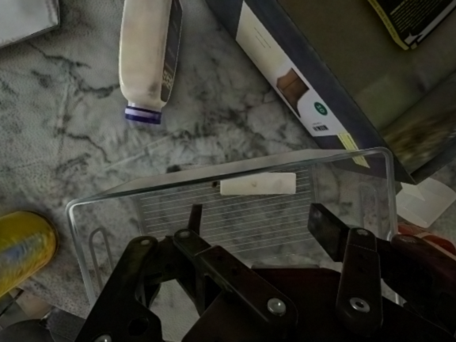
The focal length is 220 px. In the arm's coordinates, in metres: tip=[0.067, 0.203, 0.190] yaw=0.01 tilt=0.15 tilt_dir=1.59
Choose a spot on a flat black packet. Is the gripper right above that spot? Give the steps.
Flat black packet: pixel (442, 9)
Going straight down, the gripper lands at: (236, 183)
Offset right in the image ≈ 0.246 m
Offset up in the image ≈ 0.210 m
Image right, in the arm's axes = (cos(yaw), sin(yaw)) = (cos(0.01), sin(0.01)) = (1.000, 0.010)
Image up, in the arm's axes = (-sin(yaw), cos(yaw)) = (-0.010, 1.000)
Move = offset right × image right + offset up × image up = 0.246 × (1.000, 0.010) + 0.210 × (-0.010, 1.000) = (0.244, 0.212) m
Target = tip + move = (0.067, 0.203) + (0.244, 0.212) = (0.311, 0.415) m
Distance to move = √(0.244² + 0.212²) = 0.323 m
Lined up (within 0.02 m)? 0.323 ≥ 0.02, so no
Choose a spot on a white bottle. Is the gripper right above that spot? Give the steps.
White bottle: pixel (150, 83)
Going straight down, the gripper lands at: (236, 183)
Offset right in the image ≈ -0.091 m
Offset up in the image ≈ 0.109 m
Image right, in the arm's axes = (cos(yaw), sin(yaw)) = (cos(0.01), sin(0.01)) = (1.000, 0.010)
Image up, in the arm's axes = (-sin(yaw), cos(yaw)) = (-0.010, 1.000)
Move = offset right × image right + offset up × image up = -0.091 × (1.000, 0.010) + 0.109 × (-0.010, 1.000) = (-0.092, 0.108) m
Target = tip + move = (0.067, 0.203) + (-0.092, 0.108) = (-0.025, 0.311) m
Distance to move = √((-0.092)² + 0.108²) = 0.142 m
Lined up (within 0.02 m)? 0.142 ≥ 0.02, so no
